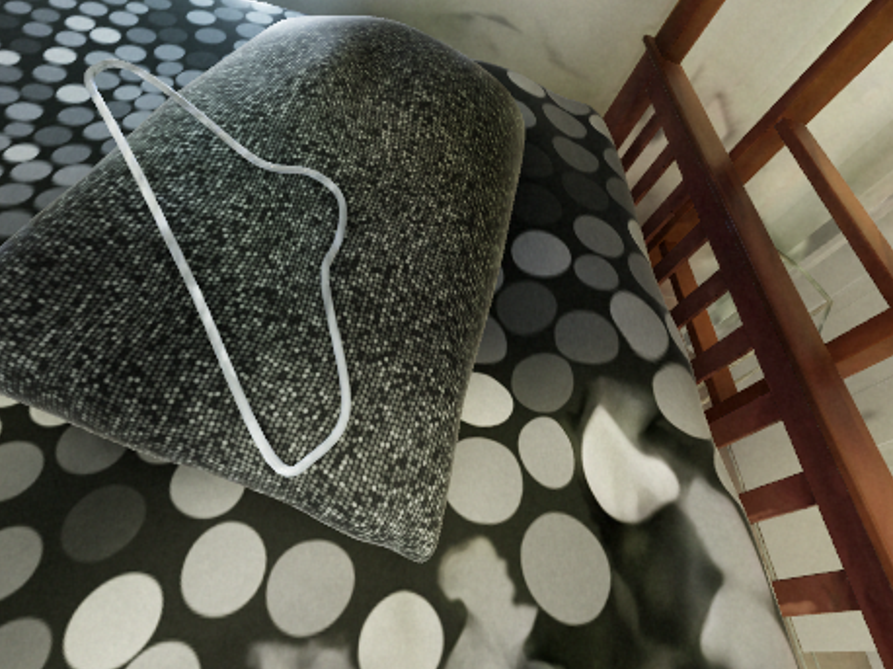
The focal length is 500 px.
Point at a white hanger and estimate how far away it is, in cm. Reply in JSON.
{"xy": [242, 402], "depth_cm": 35.4}
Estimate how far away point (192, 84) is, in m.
0.571
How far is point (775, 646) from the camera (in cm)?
46.3
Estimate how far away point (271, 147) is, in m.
0.490
